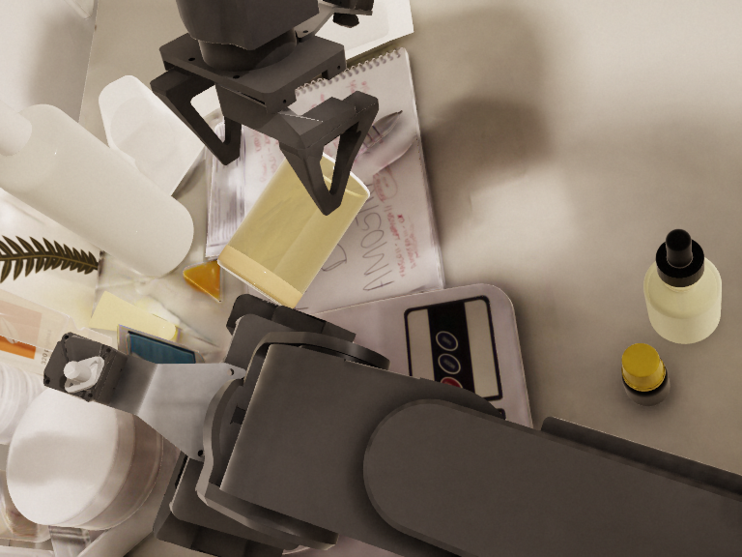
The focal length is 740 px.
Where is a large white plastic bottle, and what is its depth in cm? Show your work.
Pixel: (98, 208)
Edge pixels: (73, 231), (119, 155)
Size in the image = √((119 − 73)² + (231 − 155)²) = 89 px
Actual size ≈ 6.6 cm
Distance from the camera = focal length × actual size ÷ size in the image = 740 × 6.6 ÷ 89 = 54.9 cm
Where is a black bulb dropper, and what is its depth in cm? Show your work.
Pixel: (682, 268)
Edge pixels: (662, 243), (698, 279)
Size in the image = √((698 − 662)² + (279 − 243)²) = 51 px
Actual size ≈ 2.5 cm
Distance from the camera = focal length × actual size ÷ size in the image = 740 × 2.5 ÷ 51 = 36.3 cm
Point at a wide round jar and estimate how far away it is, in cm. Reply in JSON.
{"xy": [126, 499], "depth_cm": 48.1}
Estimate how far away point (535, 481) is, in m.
0.222
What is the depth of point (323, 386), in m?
0.266
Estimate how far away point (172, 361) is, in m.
0.540
